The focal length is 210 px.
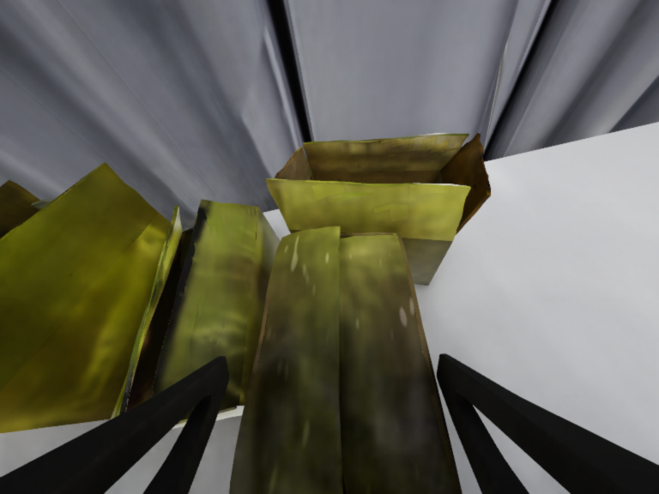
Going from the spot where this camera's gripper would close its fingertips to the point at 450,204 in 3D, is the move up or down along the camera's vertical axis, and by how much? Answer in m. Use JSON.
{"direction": "up", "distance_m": 0.084}

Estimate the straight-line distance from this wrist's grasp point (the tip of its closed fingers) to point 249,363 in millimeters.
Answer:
74

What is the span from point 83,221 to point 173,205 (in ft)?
0.939

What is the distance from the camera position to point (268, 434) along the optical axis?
0.095 meters

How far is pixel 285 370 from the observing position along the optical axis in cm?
10.8

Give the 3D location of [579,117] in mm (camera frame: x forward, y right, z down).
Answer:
(308, 362, -187)

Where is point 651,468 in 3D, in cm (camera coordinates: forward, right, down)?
(4.2, 6.4, 4.4)

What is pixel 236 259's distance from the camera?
16.9 centimetres

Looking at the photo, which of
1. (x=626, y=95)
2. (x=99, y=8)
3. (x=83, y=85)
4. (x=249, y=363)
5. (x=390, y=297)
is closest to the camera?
(x=390, y=297)

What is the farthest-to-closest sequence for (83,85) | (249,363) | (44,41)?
(83,85)
(44,41)
(249,363)

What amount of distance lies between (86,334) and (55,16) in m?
0.265

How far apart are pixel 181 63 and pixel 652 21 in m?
0.502

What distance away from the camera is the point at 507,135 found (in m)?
0.320

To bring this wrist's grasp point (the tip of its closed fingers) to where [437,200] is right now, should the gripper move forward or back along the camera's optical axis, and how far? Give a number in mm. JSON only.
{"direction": "forward", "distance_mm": 40}

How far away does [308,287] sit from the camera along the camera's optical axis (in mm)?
130

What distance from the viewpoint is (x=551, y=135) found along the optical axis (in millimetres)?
308

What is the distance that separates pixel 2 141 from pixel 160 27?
0.226 m

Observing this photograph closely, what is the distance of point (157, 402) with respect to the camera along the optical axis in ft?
0.212

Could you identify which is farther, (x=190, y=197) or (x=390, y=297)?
(x=190, y=197)

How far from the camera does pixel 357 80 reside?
0.714 ft

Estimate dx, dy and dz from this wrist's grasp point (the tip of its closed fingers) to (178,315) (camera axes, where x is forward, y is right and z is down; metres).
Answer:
(0.028, -0.093, -0.015)

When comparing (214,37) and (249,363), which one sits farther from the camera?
(214,37)

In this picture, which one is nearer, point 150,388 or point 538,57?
point 150,388

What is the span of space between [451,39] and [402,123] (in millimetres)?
79

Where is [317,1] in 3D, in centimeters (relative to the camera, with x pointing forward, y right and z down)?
(17.8, -1.0, -20.5)

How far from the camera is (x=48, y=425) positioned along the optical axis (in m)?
0.127

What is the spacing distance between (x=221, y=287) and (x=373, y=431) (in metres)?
0.124
